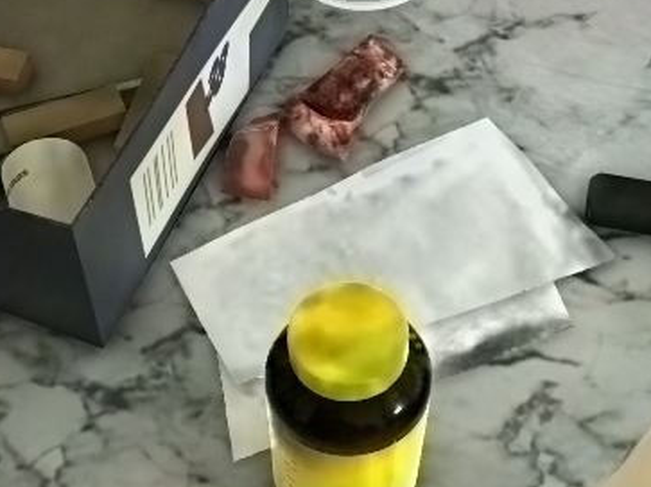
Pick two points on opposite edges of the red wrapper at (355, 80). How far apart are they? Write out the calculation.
Actual size ≈ 3.6 cm
Endpoints: (336, 64), (376, 99)
Size in the image = √((376 - 336)² + (99 - 64)²) = 53 px
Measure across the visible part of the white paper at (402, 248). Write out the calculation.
Actual size ≈ 23.5 cm
Endpoints: (204, 329), (550, 188)
Size in the image = √((550 - 204)² + (329 - 188)²) = 374 px
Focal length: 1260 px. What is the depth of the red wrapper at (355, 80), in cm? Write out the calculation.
Depth = focal length · actual size / size in the image = 1260 · 3.6 / 53 = 85.6 cm
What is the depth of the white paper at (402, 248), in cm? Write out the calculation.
Depth = focal length · actual size / size in the image = 1260 · 23.5 / 374 = 79.2 cm
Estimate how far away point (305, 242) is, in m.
0.771
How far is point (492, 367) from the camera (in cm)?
73.3
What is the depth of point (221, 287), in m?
0.754
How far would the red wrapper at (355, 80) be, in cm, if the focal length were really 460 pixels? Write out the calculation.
Depth = focal length · actual size / size in the image = 460 · 3.6 / 53 = 31.2 cm
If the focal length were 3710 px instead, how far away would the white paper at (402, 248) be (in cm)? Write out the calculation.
Depth = focal length · actual size / size in the image = 3710 · 23.5 / 374 = 233.1 cm
